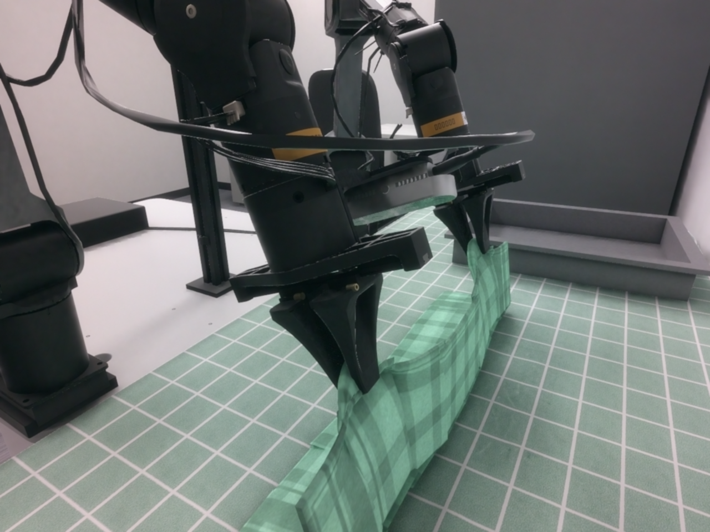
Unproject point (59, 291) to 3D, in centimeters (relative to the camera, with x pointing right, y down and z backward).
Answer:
(-28.1, 2.4, -41.6)

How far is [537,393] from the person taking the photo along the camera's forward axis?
1.509 ft

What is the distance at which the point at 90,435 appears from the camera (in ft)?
1.340

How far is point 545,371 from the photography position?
1.622ft

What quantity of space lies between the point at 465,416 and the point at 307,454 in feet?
0.521

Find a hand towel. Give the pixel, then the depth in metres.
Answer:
(445,358), 0.365 metres

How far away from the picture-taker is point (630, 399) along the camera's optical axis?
0.450m

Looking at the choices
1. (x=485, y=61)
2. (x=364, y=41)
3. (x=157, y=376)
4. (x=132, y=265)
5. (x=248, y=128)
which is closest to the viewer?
(x=248, y=128)

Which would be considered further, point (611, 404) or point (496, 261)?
point (496, 261)

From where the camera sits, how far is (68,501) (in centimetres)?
34.4

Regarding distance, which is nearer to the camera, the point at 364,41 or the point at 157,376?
the point at 157,376

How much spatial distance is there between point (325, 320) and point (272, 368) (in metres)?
0.272

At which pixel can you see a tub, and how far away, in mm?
(610, 253), 670 mm

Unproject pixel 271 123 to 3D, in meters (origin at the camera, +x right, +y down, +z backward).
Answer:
(-0.044, -0.075, -0.231)

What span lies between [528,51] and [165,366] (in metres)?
1.263

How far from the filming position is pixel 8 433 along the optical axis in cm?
93.2

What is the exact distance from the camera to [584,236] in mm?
907

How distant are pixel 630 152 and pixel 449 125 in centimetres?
100.5

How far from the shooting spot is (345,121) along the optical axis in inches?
31.66
